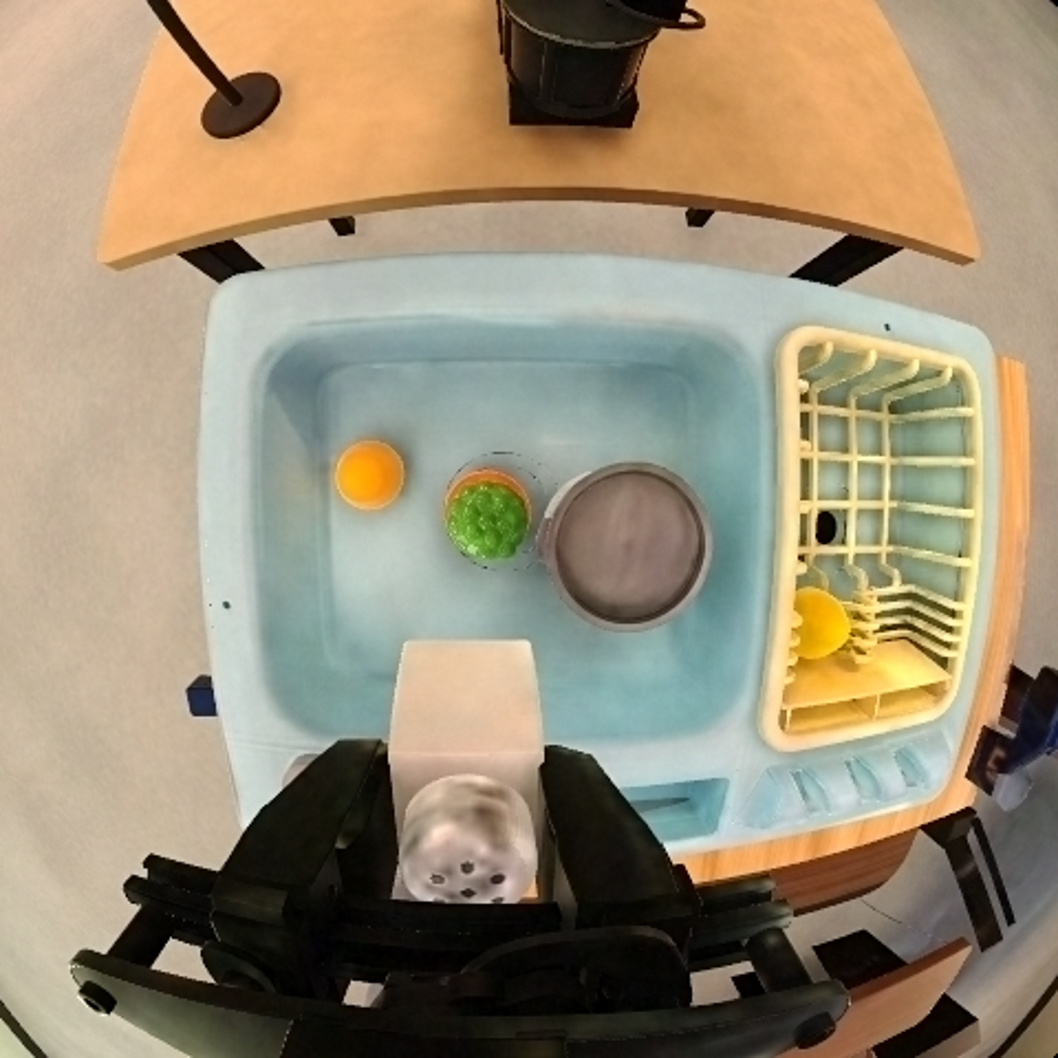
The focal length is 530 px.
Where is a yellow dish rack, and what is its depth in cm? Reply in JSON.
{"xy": [827, 710], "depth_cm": 21.3}
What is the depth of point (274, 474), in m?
0.210
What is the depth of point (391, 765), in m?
0.090
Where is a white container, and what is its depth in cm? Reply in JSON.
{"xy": [490, 710], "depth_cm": 10.5}
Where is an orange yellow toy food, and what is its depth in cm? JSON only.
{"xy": [360, 477], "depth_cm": 21.2}
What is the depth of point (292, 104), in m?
0.302
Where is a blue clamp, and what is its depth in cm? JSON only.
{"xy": [1043, 697], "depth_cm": 23.4}
